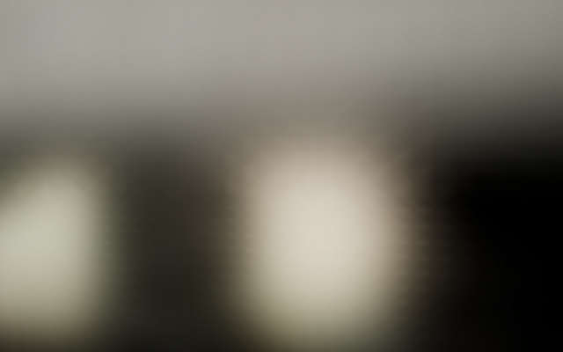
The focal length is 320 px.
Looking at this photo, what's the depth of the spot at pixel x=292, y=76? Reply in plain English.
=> 45.8 centimeters or so.
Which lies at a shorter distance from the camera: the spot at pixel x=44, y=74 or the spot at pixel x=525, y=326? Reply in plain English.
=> The spot at pixel x=525, y=326, by the look of it.
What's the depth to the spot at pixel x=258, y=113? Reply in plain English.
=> The camera is 47.1 centimeters from the spot at pixel x=258, y=113.
